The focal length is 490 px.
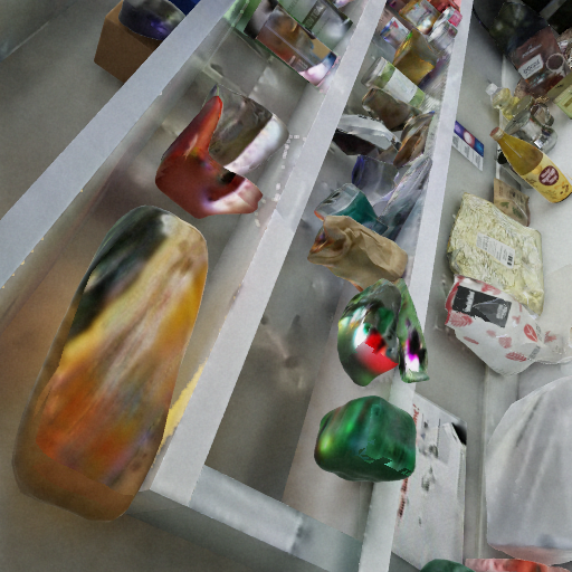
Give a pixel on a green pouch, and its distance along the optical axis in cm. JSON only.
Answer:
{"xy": [377, 445], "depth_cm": 50.9}

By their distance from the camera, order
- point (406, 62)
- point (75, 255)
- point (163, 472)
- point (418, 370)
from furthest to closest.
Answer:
1. point (406, 62)
2. point (75, 255)
3. point (418, 370)
4. point (163, 472)

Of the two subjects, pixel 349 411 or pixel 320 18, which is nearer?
pixel 349 411

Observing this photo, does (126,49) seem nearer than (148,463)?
No

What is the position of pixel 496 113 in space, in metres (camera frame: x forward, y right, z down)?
(1.659, 0.710, -0.582)

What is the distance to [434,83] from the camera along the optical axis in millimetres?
1153

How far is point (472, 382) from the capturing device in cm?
104.3

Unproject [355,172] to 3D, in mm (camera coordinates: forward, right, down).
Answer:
(967, 137, -223)

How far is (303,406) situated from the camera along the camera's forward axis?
79.8 centimetres

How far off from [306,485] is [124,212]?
48.6cm

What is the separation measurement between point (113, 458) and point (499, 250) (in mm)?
1054

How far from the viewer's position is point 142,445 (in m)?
0.474

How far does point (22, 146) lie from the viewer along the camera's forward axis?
2.356 ft

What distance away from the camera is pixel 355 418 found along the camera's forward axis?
532 millimetres

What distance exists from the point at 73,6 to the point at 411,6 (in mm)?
928

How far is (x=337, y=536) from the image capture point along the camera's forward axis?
20.28 inches

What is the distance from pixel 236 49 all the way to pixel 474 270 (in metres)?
0.733

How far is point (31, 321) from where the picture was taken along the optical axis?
63.1 centimetres
